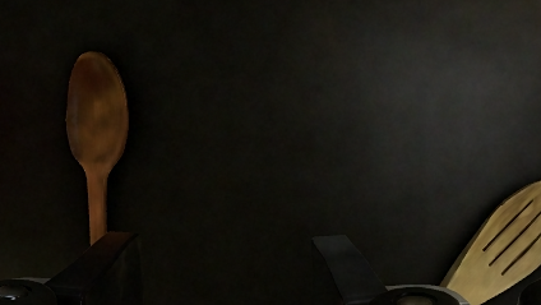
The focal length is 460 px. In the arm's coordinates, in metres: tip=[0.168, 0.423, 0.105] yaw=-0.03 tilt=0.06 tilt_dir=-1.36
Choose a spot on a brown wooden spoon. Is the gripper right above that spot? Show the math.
Brown wooden spoon: at (88, 93)
Where the gripper would land: (237, 160)
Error right in the picture ≈ -0.085 m
Error up in the picture ≈ 0.037 m
Picture right, in the arm's axes = (cos(yaw), sin(yaw)) = (cos(-0.03), sin(-0.03)) = (1.000, -0.030)
Picture up, in the arm's axes = (-sin(yaw), cos(yaw)) = (0.030, 1.000)
Move = error right · picture right + error up · picture up = -0.085 · (1.000, -0.030) + 0.037 · (0.030, 1.000) = (-0.084, 0.040) m
New position = tip + move = (0.168, 0.423) + (-0.084, 0.040) = (0.084, 0.463) m
Length of the move = √((-0.084)² + 0.040²) = 0.093 m
Lined up (within 0.02 m)? 0.093 ≥ 0.02, so no
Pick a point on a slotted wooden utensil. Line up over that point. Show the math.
Slotted wooden utensil: at (532, 212)
Where the gripper would land: (237, 160)
Error right in the picture ≈ 0.191 m
Error up in the picture ≈ -0.041 m
Picture right, in the arm's axes = (cos(yaw), sin(yaw)) = (cos(-0.03), sin(-0.03)) = (1.000, -0.030)
Picture up, in the arm's axes = (-sin(yaw), cos(yaw)) = (0.030, 1.000)
Move = error right · picture right + error up · picture up = 0.191 · (1.000, -0.030) + (-0.041) · (0.030, 1.000) = (0.190, -0.047) m
New position = tip + move = (0.168, 0.423) + (0.190, -0.047) = (0.358, 0.376) m
Length of the move = √(0.190² + (-0.047)²) = 0.196 m
Lined up to begin with (within 0.02 m)? 0.196 ≥ 0.02, so no
